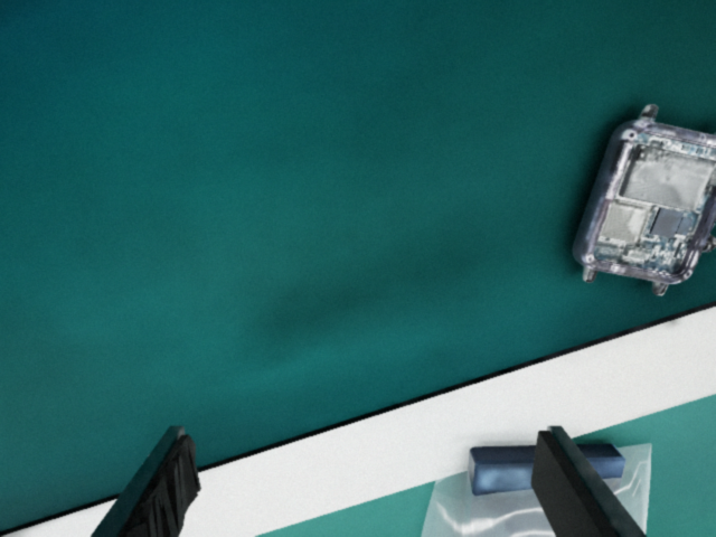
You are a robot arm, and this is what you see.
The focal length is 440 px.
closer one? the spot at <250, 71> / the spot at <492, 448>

spot at <250, 71>

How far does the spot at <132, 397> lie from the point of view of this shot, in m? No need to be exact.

0.16

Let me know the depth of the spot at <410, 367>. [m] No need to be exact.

0.16

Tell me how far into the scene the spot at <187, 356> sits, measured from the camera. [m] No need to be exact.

0.16

